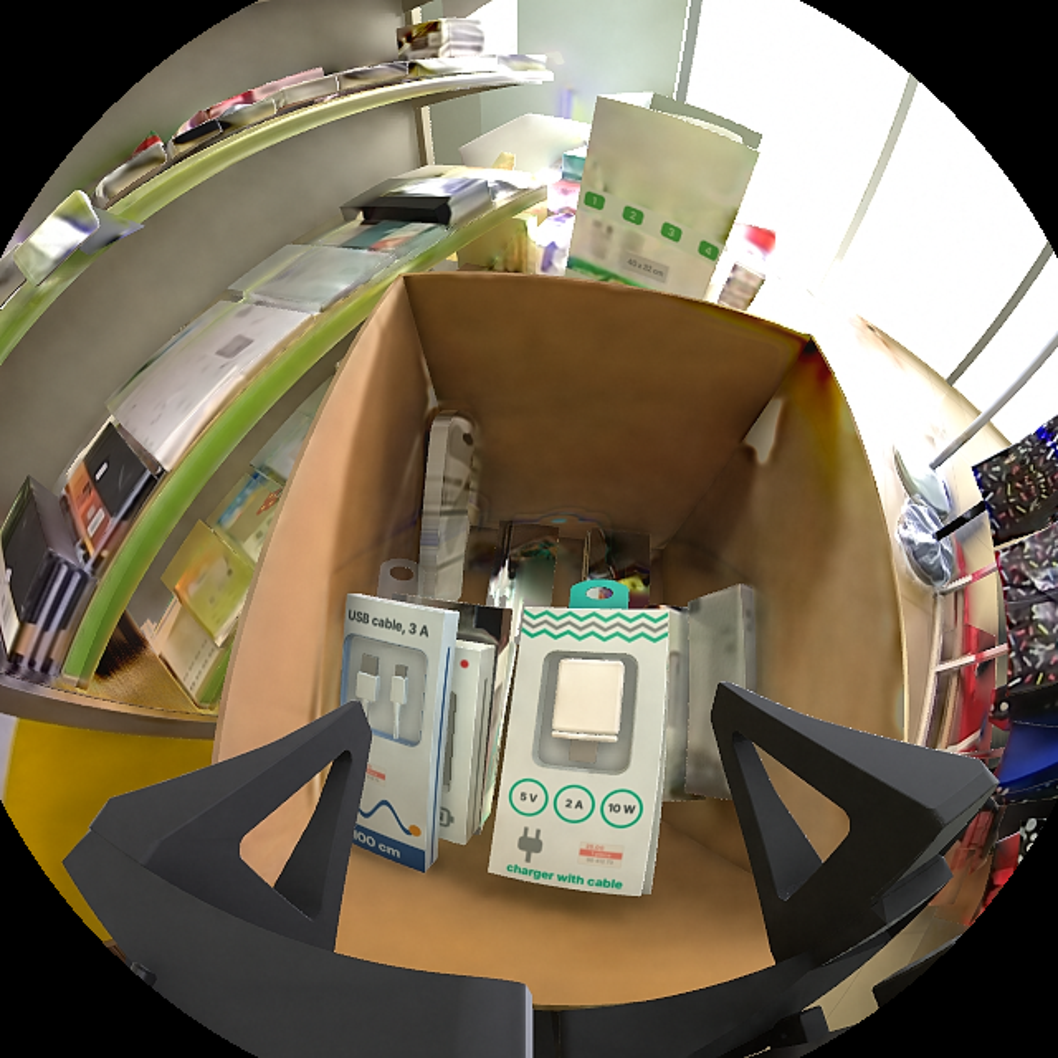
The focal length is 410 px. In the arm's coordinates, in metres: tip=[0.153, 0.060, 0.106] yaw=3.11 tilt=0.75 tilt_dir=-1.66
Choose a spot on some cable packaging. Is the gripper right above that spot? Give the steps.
Cable packaging: at (392, 658)
Where the gripper would land: (531, 713)
Gap right in the picture ~ -0.084 m
Gap up in the picture ~ 0.033 m
Picture right, in the arm's axes = (cos(yaw), sin(yaw)) = (cos(3.11), sin(3.11)) = (-1.000, 0.032)
Picture up, in the arm's axes = (-sin(yaw), cos(yaw)) = (-0.032, -1.000)
Move = gap right * picture right + gap up * picture up = -0.084 * (-1.000, 0.032) + 0.033 * (-0.032, -1.000) = (0.083, -0.036) m
Target = tip + move = (0.153, 0.060) + (0.083, -0.036) = (0.236, 0.024) m
Length of the move = sqrt(0.083**2 + (-0.036)**2) = 0.090 m
Lined up (within 0.02 m)? 0.090 >= 0.02, so no
